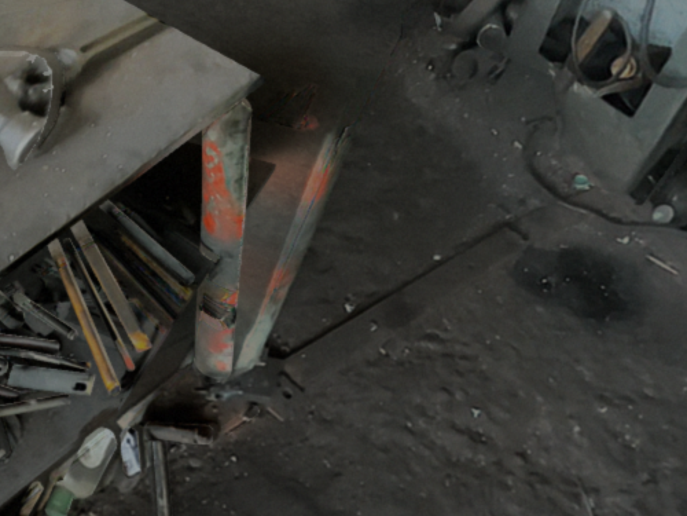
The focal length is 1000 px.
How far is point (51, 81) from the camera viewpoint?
3.079ft

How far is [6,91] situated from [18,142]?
6.4cm

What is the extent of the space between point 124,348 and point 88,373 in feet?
0.156

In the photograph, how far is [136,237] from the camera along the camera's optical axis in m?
1.197

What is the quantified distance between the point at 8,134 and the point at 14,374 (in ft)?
0.971

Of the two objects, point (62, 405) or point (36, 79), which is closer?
point (36, 79)

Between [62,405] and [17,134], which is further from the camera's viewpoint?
[62,405]

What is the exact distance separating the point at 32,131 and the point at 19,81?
63 millimetres

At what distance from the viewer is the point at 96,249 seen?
1179 millimetres

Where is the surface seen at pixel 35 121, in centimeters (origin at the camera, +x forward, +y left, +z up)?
(89.7, 28.8, 12.6)

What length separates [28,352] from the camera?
3.510ft

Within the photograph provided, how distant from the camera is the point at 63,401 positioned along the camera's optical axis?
1.035 metres

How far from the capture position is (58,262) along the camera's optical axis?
1.151 meters

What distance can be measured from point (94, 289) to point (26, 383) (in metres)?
0.140

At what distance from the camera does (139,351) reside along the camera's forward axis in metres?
1.098

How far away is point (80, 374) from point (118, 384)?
0.148 feet

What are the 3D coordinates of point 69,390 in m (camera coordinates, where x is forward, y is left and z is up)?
(1.049, 0.293, -0.140)

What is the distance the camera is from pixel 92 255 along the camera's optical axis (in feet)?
3.845

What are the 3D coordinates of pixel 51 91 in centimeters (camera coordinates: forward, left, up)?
(93.1, 28.3, 16.0)

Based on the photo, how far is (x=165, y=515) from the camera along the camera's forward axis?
1.212 m
